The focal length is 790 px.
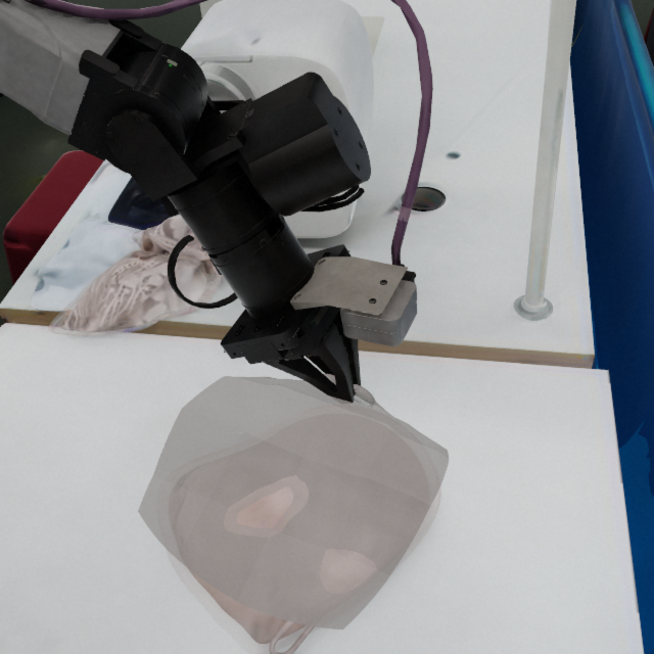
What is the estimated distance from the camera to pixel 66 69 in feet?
1.44

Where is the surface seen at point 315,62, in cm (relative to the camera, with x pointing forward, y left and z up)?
(64.4, 1.0, 21.6)

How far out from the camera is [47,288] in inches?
29.95

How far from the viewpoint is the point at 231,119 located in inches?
19.45

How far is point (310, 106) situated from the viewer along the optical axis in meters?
0.46

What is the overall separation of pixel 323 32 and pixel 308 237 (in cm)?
18.9

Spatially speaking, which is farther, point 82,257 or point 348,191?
point 82,257

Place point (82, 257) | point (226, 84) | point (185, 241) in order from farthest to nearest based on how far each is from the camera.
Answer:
1. point (82, 257)
2. point (226, 84)
3. point (185, 241)

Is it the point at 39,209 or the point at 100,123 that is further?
the point at 39,209

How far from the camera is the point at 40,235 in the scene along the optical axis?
1.35m

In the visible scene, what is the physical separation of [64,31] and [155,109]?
0.07 m

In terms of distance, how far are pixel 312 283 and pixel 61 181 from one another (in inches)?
42.64

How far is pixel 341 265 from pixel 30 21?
24.0 centimetres

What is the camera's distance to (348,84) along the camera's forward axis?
669 millimetres

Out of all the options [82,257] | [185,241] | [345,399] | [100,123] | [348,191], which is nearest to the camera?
[100,123]

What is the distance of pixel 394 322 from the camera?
49.6cm

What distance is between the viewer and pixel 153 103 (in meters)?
0.45

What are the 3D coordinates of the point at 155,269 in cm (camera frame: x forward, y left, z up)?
(74.3, 16.1, 5.4)

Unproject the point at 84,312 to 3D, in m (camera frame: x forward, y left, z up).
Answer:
(0.727, 0.224, 0.014)

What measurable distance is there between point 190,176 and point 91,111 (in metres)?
0.07

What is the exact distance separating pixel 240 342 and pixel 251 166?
4.78 inches

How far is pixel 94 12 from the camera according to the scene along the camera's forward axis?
1.517 feet

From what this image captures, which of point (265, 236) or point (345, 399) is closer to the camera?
point (265, 236)
